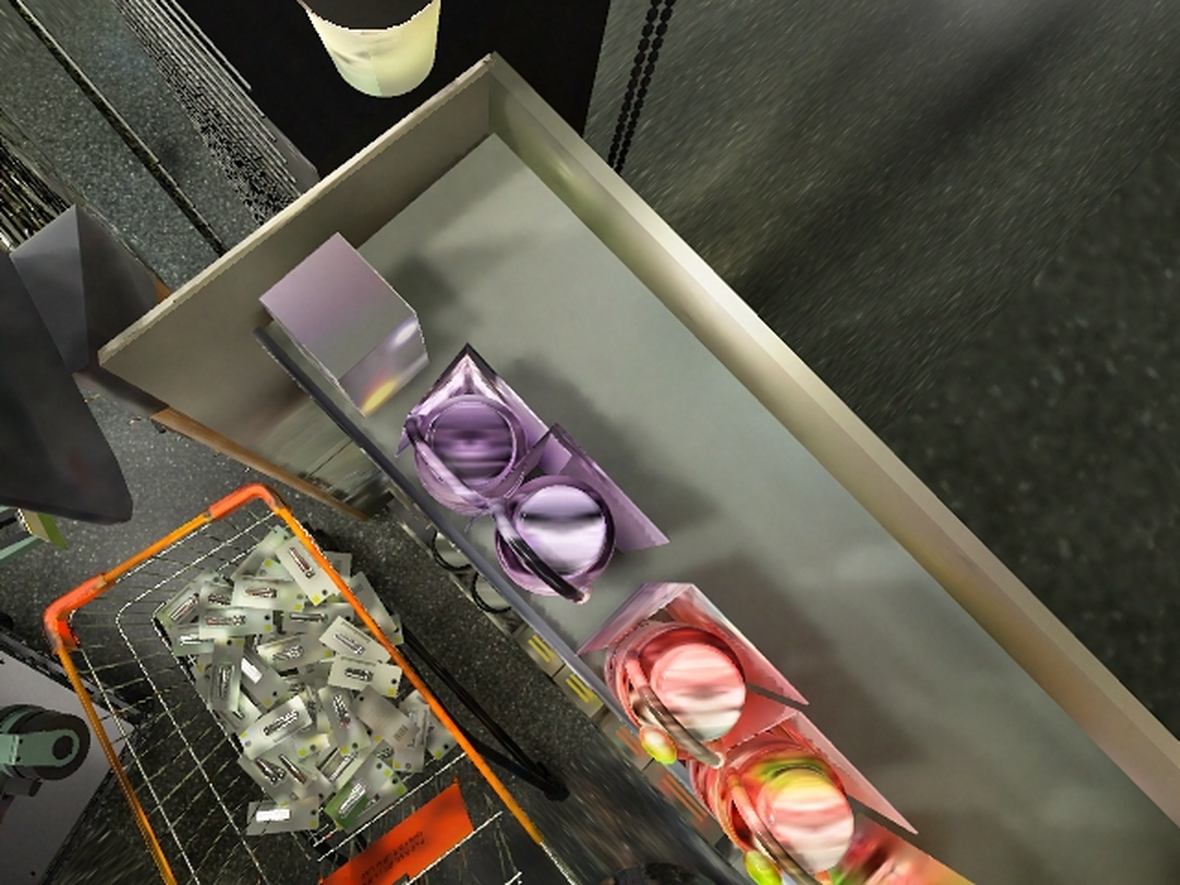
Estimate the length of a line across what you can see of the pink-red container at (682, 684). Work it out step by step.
Physical size ≈ 9.2 cm
Edge pixels: (638, 728), (738, 630)
Apparent size = sqrt((738 - 638)^2 + (728 - 630)^2) = 140 px
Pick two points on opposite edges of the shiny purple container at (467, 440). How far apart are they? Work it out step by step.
Physical size ≈ 8.9 cm
Edge pixels: (424, 484), (516, 392)
Apparent size = sqrt((516 - 424)^2 + (484 - 392)^2) = 130 px
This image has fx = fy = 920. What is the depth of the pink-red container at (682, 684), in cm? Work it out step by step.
Depth = focal length * physical size / apparent size = 920 * 9.2 / 140 = 60.5 cm
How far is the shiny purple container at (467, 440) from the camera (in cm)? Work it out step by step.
Depth = focal length * physical size / apparent size = 920 * 8.9 / 130 = 63.0 cm
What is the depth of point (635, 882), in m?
1.971
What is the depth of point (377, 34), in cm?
59.3
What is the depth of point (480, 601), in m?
1.718
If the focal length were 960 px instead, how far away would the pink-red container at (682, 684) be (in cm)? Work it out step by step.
Depth = focal length * physical size / apparent size = 960 * 9.2 / 140 = 63.1 cm
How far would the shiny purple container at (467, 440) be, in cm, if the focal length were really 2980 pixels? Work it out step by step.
Depth = focal length * physical size / apparent size = 2980 * 8.9 / 130 = 204.0 cm
